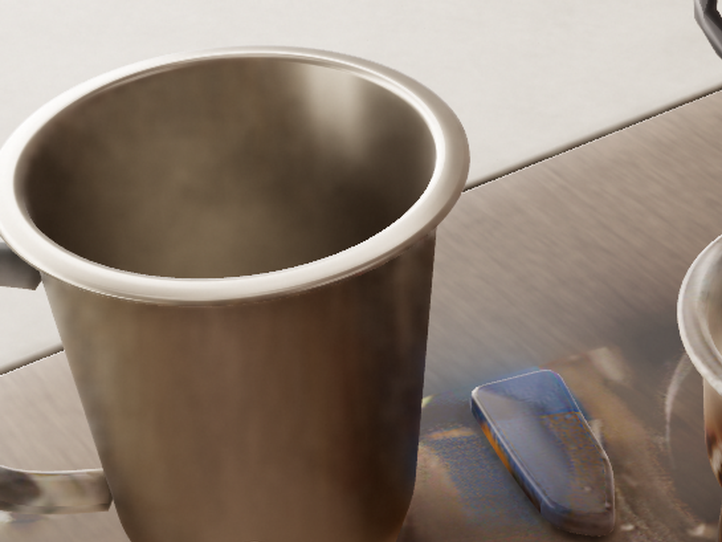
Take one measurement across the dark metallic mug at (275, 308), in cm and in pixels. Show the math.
Actual size ≈ 11.2 cm
Edge pixels: (50, 308), (430, 308)
Apparent size = 430 - 50 = 380 px
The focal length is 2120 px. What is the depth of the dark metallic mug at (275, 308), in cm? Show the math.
Distance = focal length × actual size / apparent size = 2120 × 11.2 / 380 = 62.5 cm
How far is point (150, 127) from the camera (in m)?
0.686
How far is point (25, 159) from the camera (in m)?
0.637
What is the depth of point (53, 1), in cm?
104.3
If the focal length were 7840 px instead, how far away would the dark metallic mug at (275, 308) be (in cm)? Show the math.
Distance = focal length × actual size / apparent size = 7840 × 11.2 / 380 = 231.1 cm
